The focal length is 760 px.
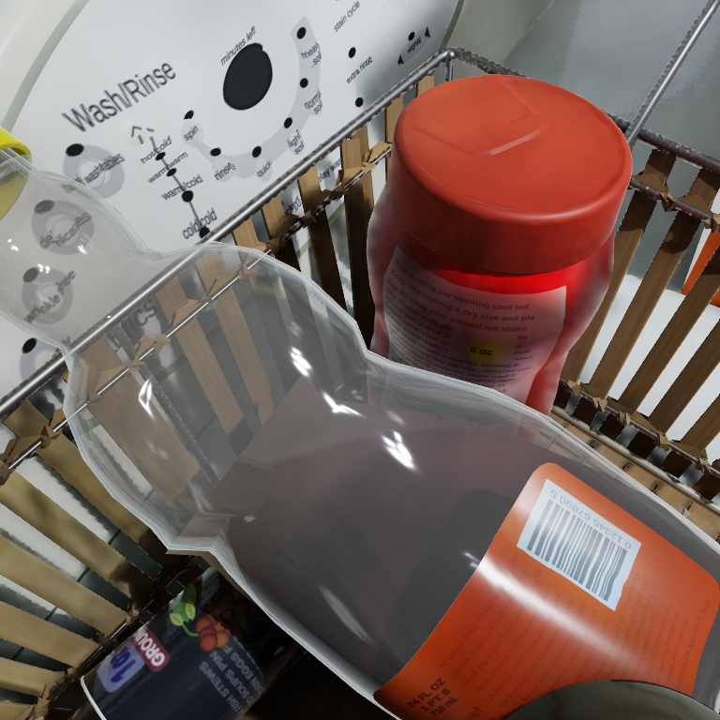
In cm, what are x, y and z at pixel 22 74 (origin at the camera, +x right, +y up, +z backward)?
(-10.8, 9.1, -24.2)

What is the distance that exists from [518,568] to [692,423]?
16.7cm

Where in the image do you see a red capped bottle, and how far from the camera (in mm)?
(449,232), 187 mm

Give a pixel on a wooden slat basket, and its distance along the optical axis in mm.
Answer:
(696,452), 273 mm

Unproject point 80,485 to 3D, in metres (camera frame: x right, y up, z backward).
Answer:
(-0.082, -0.037, -0.224)

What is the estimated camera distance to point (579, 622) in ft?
0.595

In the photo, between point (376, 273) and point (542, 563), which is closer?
point (542, 563)

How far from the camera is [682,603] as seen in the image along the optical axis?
193mm

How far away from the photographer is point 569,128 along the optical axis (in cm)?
20.2

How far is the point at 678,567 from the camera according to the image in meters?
0.196

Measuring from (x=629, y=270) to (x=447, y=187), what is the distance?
21.1 centimetres

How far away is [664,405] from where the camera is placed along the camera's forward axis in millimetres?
276

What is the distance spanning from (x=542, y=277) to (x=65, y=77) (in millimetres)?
172

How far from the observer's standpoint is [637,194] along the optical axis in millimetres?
259

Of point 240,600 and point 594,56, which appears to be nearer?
point 240,600

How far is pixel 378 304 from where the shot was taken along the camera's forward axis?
0.741ft

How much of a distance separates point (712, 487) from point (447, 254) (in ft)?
0.500

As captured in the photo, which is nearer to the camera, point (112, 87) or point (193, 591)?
point (193, 591)

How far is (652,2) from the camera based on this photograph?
50.1cm
